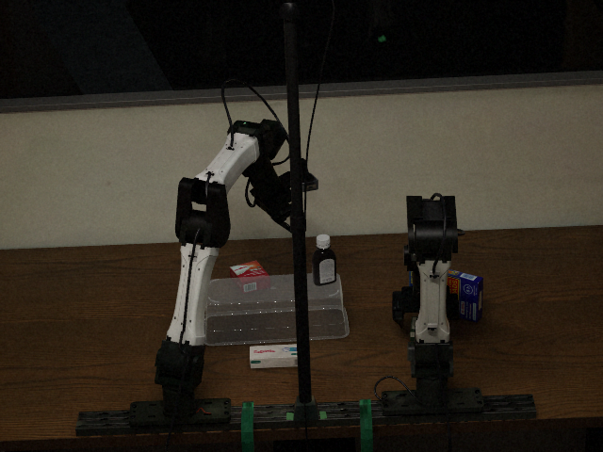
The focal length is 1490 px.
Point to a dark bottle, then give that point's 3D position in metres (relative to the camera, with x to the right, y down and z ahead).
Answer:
[326,277], at (0.054, 0.111, 3.212)

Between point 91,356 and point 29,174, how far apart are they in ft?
1.89

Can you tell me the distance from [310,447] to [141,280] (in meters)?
0.55

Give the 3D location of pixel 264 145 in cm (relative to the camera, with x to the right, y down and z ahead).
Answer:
(-7.6, -16.4, 302.8)

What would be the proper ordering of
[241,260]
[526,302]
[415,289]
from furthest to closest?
[241,260] > [526,302] > [415,289]

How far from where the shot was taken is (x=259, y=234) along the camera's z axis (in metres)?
3.64

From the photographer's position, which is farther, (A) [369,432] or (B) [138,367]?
(B) [138,367]

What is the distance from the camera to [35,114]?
3.48m

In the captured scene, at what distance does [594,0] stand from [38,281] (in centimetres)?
144.8

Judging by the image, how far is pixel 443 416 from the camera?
2.93m

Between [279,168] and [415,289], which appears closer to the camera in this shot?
[415,289]

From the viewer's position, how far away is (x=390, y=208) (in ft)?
11.86

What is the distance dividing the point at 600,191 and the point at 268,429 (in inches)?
45.13

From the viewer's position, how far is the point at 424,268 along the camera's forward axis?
277.6 centimetres

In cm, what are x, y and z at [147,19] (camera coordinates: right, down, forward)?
(-35.4, -47.5, 341.5)

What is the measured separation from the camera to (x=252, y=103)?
11.415 feet

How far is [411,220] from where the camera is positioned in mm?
2758

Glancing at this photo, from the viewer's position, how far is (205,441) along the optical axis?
2.94 m
